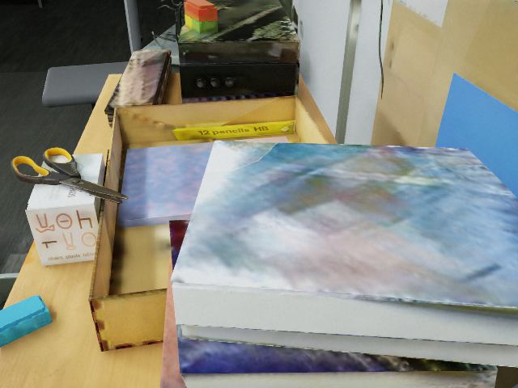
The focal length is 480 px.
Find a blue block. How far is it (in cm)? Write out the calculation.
Pixel: (33, 319)
Edges: (13, 304), (27, 334)
Size in the image = √((27 − 13)² + (334 − 304)²) = 33 px
Physical size ≈ 3.7 cm
Depth = focal length × physical size / size in the image = 480 × 3.7 / 33 = 53.8 cm
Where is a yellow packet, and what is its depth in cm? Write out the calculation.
Pixel: (282, 125)
Edges: (174, 135), (293, 126)
Size in the image = √((293 − 174)² + (135 − 126)²) = 119 px
Physical size ≈ 23.4 cm
Depth = focal length × physical size / size in the image = 480 × 23.4 / 119 = 94.4 cm
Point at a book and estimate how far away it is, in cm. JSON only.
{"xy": [287, 261], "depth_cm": 27.5}
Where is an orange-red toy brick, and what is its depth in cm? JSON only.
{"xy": [205, 8], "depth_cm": 95.9}
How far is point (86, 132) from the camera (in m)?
0.977
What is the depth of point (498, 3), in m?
0.889
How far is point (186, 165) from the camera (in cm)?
83.1
